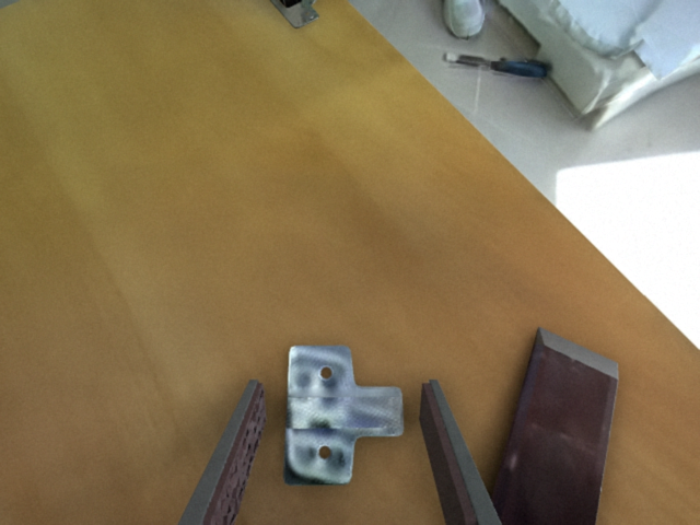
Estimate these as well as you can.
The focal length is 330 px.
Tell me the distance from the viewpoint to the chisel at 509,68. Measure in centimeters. 79.7 centimeters
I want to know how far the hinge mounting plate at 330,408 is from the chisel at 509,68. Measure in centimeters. 92.4 centimeters
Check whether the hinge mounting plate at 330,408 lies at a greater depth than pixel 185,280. no
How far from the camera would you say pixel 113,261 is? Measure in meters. 0.168 meters
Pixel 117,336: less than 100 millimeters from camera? no
